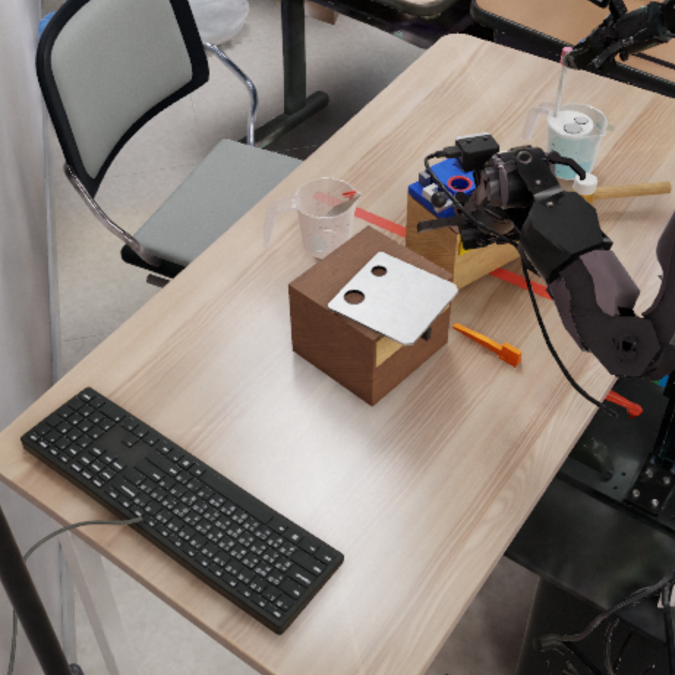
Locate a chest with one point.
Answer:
(352, 360)

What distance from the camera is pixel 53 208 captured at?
2710 millimetres

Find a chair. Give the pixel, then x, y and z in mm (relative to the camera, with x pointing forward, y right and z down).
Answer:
[101, 62], at (1867, -433, -506)

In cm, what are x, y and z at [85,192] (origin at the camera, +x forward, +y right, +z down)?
(179.9, -44.4, -25.6)

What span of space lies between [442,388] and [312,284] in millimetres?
218

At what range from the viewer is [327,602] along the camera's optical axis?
44.86 inches

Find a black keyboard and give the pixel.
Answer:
[142, 479]

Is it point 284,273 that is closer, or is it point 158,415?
point 158,415

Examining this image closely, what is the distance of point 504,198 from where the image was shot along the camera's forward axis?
3.450ft

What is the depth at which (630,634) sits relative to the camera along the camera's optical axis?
1.40 m

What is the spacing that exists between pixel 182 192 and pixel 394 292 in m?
0.89

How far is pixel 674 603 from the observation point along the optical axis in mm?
1362

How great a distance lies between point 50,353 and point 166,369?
3.235 ft

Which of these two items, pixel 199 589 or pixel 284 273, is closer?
pixel 199 589

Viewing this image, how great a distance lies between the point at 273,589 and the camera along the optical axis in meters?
1.13

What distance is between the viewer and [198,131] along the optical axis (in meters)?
2.98

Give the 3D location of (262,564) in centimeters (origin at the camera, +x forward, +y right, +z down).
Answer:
(115.1, -8.3, 25.1)

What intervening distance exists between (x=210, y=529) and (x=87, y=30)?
1047 millimetres

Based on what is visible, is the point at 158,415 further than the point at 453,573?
Yes

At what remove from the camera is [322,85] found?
123.05 inches

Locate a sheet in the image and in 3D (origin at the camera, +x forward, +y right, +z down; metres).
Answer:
[398, 302], at (1.269, 0.075, -0.043)
